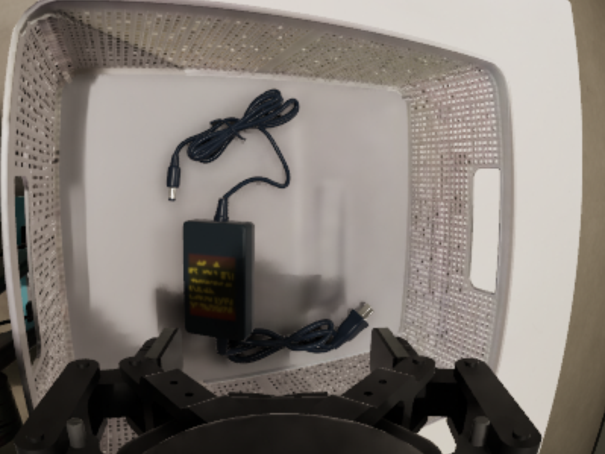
### Can you tell me whether point (x=437, y=34) or the black power cord at (x=211, y=287) is closer to the camera?
the black power cord at (x=211, y=287)

### Measure the straight-line distance from point (x=520, y=362) to the black power cord at (x=211, y=287). In centimetres, please. Roughly is fine.
roughly 51 cm

### Is point (x=213, y=381) or is point (x=557, y=307) the farther one from the camera?
point (x=557, y=307)

### Is point (x=43, y=161) out past 37 cm from the camera? True or false?
false

### If you measured straight from point (x=43, y=161) to point (x=267, y=22) with a ruler, what would you get? In centimetres, please. Roughly is fine.
roughly 17 cm

### Which one is deeper in the image, point (x=520, y=362) or point (x=258, y=20)?
point (x=520, y=362)

### Give me the direct distance from point (x=213, y=381) to point (x=258, y=20). In centimetres, please. Roughly is fine.
roughly 29 cm

